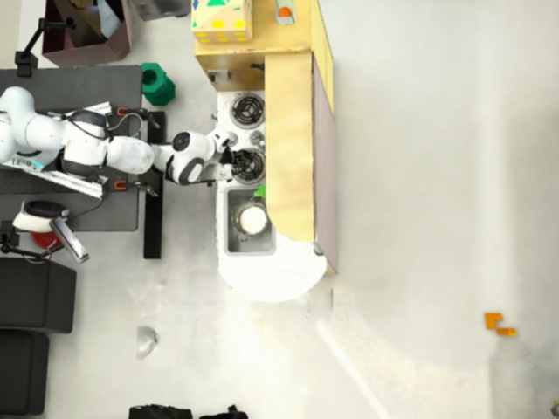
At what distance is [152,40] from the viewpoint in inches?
195.92

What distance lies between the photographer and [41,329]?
4.53m

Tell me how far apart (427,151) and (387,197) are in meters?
0.25

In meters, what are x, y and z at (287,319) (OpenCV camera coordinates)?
(0.033, 0.437, 4.715)

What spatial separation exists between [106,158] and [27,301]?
106.3 cm

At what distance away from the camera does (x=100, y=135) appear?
11.896 feet

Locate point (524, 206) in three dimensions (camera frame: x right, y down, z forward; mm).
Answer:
(969, -12, 4678)

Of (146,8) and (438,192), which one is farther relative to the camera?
(438,192)

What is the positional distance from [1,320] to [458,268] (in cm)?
177.9

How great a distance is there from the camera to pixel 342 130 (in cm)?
481.6

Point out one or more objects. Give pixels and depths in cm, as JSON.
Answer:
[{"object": "silver pot", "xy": [248, 219], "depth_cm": 428.6}, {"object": "translucent open container", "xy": [282, 3], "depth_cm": 382.4}, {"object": "green stand", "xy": [155, 91], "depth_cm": 471.5}, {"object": "orange bracket", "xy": [502, 332], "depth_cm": 459.1}, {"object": "headset", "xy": [32, 220], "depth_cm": 401.3}]

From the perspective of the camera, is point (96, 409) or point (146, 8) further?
point (96, 409)

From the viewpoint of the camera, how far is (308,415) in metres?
4.64

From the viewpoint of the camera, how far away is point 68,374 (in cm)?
478.2

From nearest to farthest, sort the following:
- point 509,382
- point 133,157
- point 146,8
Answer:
point 133,157
point 146,8
point 509,382

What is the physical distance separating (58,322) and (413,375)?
4.591 ft

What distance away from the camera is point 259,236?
4273mm

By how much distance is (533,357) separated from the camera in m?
4.58
